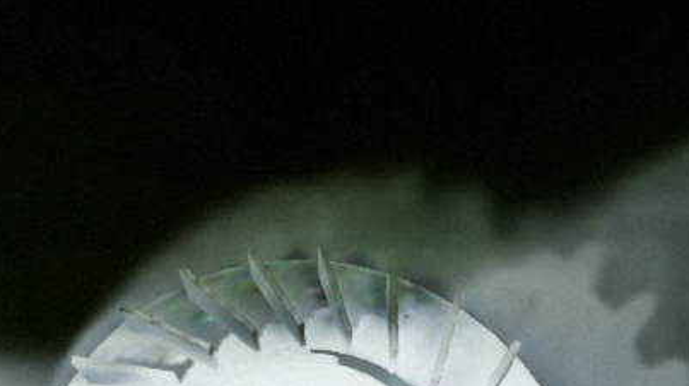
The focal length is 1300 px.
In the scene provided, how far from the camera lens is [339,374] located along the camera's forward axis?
0.260 m

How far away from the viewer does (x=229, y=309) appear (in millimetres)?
269

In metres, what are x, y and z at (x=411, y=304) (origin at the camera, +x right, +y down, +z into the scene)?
(0.015, 0.025, 0.285)

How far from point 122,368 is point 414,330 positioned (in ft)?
0.207

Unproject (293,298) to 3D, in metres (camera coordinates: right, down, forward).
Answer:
(-0.011, 0.023, 0.285)

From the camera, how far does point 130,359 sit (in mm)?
278

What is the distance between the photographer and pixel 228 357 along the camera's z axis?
10.83 inches

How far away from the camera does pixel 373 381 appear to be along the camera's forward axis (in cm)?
26.0

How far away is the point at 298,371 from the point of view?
10.26 inches

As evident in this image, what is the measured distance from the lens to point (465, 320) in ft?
0.935

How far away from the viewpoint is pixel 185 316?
28.3cm

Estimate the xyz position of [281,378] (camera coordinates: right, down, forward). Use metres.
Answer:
(-0.013, 0.037, 0.260)

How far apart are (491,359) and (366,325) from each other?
2.8 cm

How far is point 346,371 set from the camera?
0.856 feet
